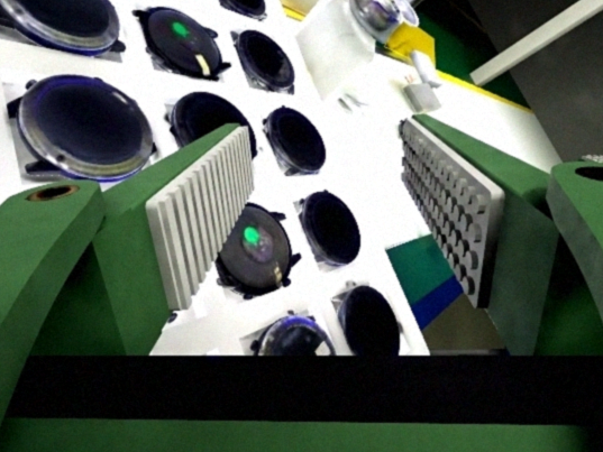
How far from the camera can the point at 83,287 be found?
4.9 centimetres

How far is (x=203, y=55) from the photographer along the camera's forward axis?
215 millimetres

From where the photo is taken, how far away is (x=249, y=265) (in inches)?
7.14

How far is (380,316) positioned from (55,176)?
0.611 ft

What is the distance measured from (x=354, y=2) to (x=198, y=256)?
11.26 inches

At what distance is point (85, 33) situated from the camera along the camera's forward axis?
167 mm

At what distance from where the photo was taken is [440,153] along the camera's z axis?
0.259 ft

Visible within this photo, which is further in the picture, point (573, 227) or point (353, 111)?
point (353, 111)

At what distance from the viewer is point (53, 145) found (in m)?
0.139

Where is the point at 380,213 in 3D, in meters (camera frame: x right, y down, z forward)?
(0.081, -0.014, 0.377)

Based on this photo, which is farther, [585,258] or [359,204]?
[359,204]

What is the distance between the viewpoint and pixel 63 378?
0.027 m

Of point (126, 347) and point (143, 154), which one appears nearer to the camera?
point (126, 347)

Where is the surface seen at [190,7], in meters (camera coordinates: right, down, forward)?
(-0.071, -0.141, 0.227)

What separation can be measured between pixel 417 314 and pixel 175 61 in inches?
67.24

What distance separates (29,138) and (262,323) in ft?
0.397

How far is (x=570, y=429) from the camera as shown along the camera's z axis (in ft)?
0.068
